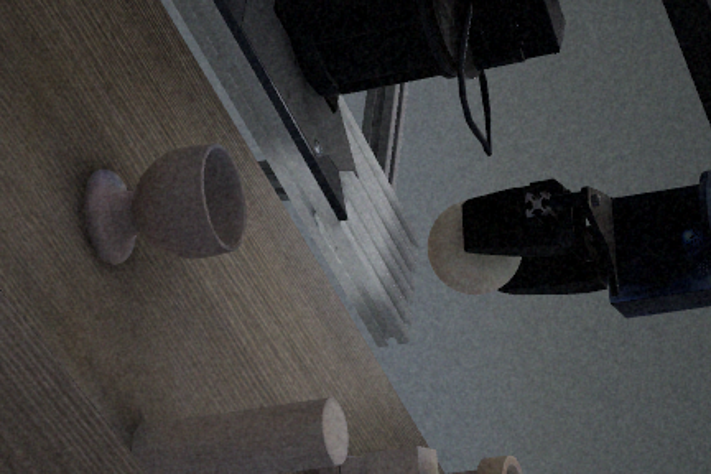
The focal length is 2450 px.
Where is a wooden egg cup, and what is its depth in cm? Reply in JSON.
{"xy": [188, 188], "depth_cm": 104.3}
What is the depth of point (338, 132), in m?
1.353
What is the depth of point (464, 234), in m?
1.060
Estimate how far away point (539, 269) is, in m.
1.094
